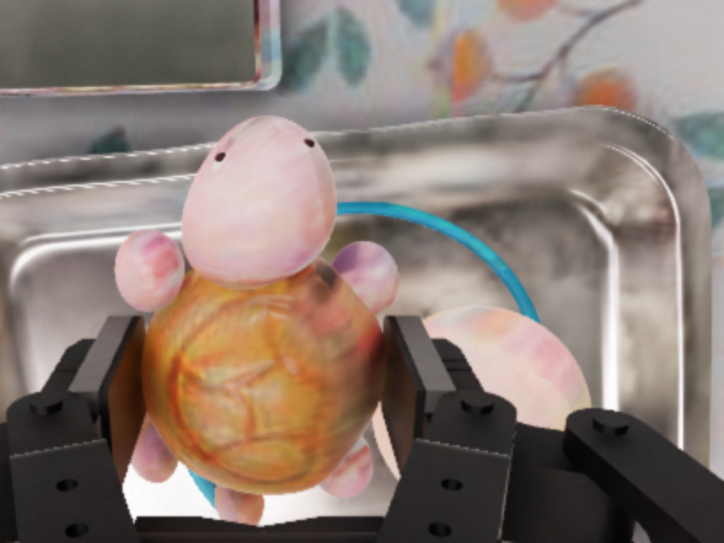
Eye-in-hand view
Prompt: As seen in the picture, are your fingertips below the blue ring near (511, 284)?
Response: Yes.

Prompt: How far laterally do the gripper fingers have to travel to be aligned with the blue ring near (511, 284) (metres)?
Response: 0.081 metres right.

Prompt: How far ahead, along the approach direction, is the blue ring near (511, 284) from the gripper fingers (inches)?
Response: About 3.7 inches.

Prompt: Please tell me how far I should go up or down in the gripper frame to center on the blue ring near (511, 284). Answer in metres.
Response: 0.015 metres down.

